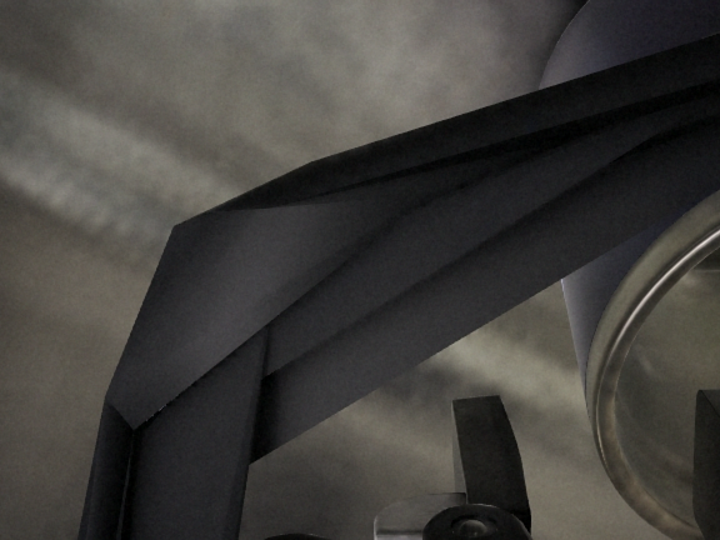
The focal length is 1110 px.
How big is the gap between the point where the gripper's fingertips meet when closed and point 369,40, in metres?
0.116

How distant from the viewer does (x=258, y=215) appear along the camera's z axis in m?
0.076

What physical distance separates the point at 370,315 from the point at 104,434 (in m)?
0.020

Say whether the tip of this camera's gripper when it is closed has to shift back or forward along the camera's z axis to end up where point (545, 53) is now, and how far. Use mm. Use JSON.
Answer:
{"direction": "forward", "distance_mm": 78}

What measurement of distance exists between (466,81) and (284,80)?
42 millimetres

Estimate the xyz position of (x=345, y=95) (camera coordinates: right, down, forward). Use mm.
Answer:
(-3, -40, 255)

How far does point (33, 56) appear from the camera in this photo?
251mm

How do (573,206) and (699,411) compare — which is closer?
(573,206)

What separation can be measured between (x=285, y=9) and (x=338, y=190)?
0.176 m

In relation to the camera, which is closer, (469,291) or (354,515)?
(469,291)

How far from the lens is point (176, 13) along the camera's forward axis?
244mm

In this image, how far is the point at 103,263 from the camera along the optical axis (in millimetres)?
261

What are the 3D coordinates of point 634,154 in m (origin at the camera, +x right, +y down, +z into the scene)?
(0.019, -0.008, 0.075)

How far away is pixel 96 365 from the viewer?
24.3 cm

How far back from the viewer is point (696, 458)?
0.548 feet

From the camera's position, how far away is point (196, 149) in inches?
10.42

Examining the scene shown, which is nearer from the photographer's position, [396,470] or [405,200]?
[405,200]

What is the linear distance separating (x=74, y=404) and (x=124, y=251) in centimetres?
4.4

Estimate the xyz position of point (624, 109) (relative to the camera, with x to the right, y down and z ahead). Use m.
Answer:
(0.017, -0.010, 0.071)

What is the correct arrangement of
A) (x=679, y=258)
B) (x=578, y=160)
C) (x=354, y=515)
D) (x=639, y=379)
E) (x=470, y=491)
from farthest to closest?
(x=354, y=515) → (x=639, y=379) → (x=679, y=258) → (x=470, y=491) → (x=578, y=160)

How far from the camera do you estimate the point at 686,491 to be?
207 millimetres

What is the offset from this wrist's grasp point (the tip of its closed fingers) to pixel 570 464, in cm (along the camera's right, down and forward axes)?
(2.2, 2.6, 13.7)

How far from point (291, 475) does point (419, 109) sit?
9.0 cm

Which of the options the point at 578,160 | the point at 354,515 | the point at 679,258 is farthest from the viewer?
the point at 354,515

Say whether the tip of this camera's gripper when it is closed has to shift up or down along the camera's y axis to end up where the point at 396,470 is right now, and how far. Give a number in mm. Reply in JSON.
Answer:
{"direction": "down", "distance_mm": 21}

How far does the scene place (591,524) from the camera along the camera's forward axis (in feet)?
0.986
